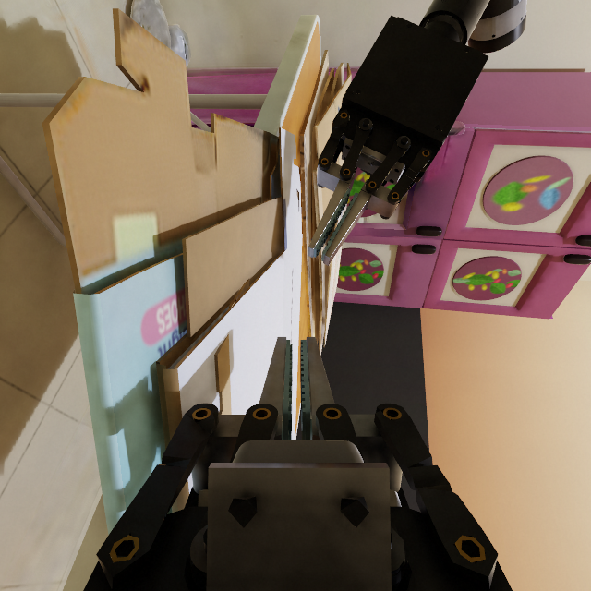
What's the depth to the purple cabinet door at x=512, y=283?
Approximately 1451 millimetres.

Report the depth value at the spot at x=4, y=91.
Close to 800 millimetres.

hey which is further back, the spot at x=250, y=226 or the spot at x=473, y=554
It would be the spot at x=250, y=226.

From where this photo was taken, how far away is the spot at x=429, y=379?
It's 1875 millimetres away.

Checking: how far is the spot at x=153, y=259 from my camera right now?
The spot at x=153, y=259 sits about 142 millimetres away.

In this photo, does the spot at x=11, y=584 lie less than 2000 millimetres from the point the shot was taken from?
Yes

